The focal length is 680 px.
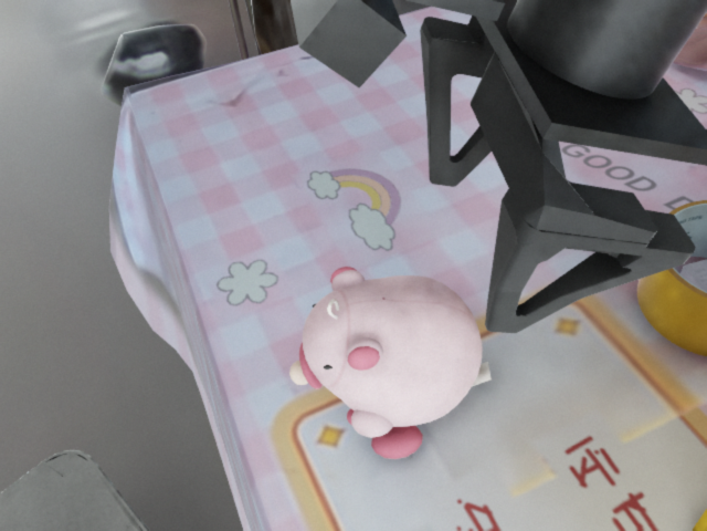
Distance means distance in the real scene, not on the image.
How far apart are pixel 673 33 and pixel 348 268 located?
0.173m

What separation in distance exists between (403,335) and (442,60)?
0.402 feet

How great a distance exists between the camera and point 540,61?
0.225m

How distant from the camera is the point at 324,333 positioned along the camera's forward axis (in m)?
0.312

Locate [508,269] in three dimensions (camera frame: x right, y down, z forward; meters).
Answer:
(0.053, 0.001, 0.232)

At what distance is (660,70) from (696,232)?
23.0 centimetres

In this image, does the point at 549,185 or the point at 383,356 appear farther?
the point at 383,356

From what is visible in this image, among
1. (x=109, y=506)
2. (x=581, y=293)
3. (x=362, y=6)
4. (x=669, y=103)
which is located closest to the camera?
(x=362, y=6)

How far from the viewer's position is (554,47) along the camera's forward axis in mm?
220

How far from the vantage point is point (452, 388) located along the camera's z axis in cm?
32.8

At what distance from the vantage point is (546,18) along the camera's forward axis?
0.219m

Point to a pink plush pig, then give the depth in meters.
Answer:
[391, 328], 0.309 meters

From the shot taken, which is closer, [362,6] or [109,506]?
[362,6]

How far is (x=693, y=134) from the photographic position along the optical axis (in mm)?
222

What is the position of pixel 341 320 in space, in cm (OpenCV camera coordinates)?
(-0.5, 2.5, 31.0)

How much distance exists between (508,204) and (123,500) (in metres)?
0.807

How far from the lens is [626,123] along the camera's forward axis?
0.701 feet

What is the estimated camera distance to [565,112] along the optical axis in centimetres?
20.7
